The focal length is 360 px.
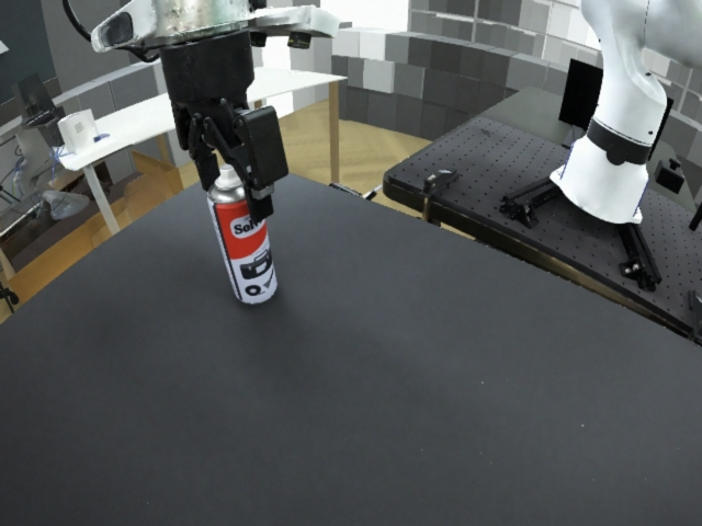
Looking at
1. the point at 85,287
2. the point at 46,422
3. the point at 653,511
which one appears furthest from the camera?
the point at 85,287

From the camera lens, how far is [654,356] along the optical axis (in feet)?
1.084

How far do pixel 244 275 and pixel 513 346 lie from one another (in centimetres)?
30.4

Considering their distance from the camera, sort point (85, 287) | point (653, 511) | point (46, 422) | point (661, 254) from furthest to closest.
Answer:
point (661, 254) → point (85, 287) → point (46, 422) → point (653, 511)

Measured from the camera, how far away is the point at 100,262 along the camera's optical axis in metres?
0.454

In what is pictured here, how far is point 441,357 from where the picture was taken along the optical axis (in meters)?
0.352

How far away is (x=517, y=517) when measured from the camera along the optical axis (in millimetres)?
225

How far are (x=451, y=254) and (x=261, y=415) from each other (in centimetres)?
31.4

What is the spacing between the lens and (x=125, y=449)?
262mm

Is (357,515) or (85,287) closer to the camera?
(357,515)

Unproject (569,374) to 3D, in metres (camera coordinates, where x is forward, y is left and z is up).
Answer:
(0.327, -0.240, -0.122)

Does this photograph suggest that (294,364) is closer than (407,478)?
No

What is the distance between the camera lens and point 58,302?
391mm

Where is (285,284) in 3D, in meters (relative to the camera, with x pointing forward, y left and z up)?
(0.428, 0.079, -0.026)

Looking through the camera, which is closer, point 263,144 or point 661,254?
point 263,144

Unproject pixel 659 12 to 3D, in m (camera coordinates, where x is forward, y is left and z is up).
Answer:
(0.255, -0.403, 0.327)

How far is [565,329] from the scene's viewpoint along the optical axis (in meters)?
0.373

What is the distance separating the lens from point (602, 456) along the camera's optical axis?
254mm

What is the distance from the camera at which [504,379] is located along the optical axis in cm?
32.9

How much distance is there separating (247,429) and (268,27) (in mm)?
360

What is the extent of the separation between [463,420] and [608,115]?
47.2cm

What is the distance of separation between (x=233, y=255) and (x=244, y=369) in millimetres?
117

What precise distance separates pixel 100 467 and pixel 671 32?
826 mm
